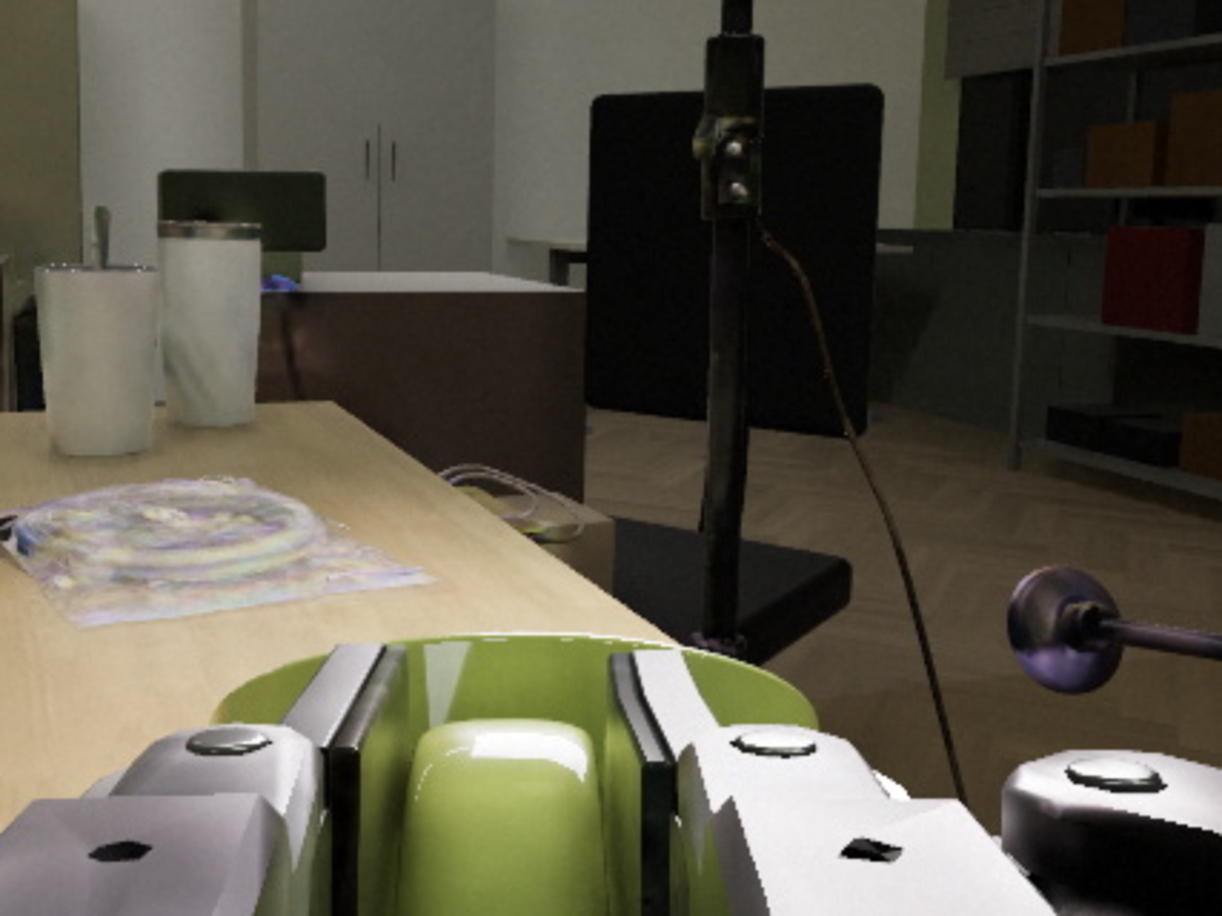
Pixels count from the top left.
Query: What's the as-the-crow-flies distance from the white tumbler @ (x=201, y=344) to the white cup @ (x=98, y=310)?
(A) 42 mm (B) 137 mm (C) 76 mm (D) 248 mm
Result: B
Query: How long do you think the white cup @ (x=98, y=310) is?
(A) 128 mm (B) 501 mm (C) 65 mm (D) 253 mm
Result: A
Query: Does the white cup @ (x=98, y=310) fit in 200 mm of space side to side?
(A) Yes (B) No
Result: A
Query: Depth of the plastic bag @ (x=238, y=525) from the viewer?
(A) 626 mm (B) 203 mm (C) 357 mm
Result: A
